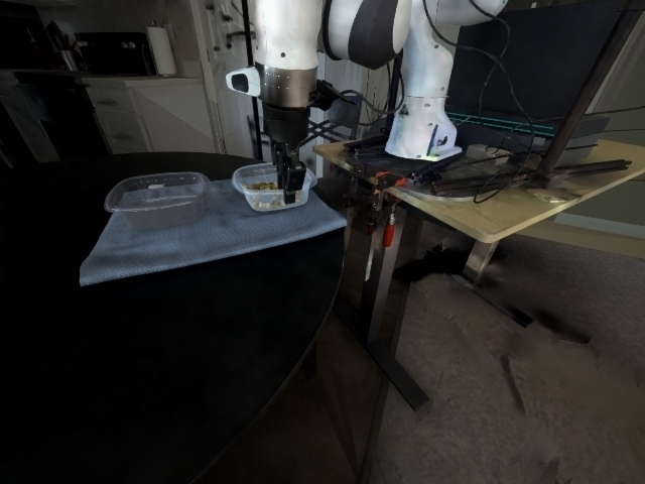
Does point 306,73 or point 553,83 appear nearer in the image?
point 306,73

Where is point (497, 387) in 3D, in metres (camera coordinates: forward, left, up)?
(1.018, -0.671, -0.559)

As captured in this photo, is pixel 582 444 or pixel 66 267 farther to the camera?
pixel 582 444

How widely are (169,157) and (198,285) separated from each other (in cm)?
68.4

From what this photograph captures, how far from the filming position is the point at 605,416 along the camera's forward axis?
0.94m

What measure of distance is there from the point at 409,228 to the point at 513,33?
136.0 centimetres

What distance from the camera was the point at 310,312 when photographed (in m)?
0.35

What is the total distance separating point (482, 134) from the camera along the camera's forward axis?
2.814 ft

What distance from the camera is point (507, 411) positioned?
0.95m

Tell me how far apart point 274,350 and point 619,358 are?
160.8 cm

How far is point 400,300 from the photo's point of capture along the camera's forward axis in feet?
4.54

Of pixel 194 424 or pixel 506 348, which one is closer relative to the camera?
pixel 194 424

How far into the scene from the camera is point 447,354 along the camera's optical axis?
1.13 meters

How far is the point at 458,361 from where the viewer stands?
1.10 meters

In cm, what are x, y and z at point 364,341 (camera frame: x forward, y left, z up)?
(114.7, -18.1, -42.9)

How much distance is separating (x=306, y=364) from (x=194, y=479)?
2.608ft

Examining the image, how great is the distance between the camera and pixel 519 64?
0.75 metres
